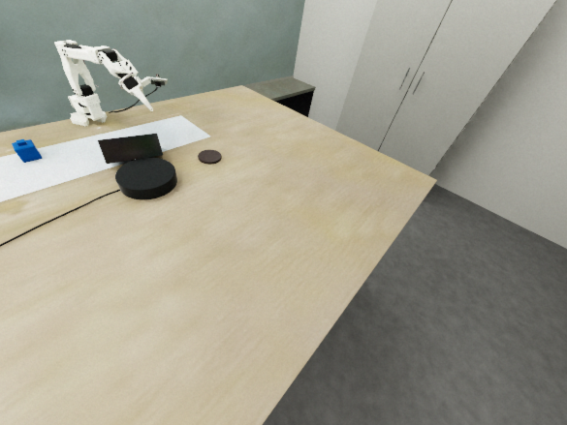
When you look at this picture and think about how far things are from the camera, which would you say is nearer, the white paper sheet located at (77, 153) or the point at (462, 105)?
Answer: The white paper sheet located at (77, 153)
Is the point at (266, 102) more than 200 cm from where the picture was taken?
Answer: No
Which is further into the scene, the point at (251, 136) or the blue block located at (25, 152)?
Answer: The point at (251, 136)
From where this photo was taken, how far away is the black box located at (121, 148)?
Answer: About 63.9 cm
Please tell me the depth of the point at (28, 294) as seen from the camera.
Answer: About 41.2 cm
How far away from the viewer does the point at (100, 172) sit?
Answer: About 66.1 cm
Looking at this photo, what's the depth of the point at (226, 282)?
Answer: About 48.8 cm
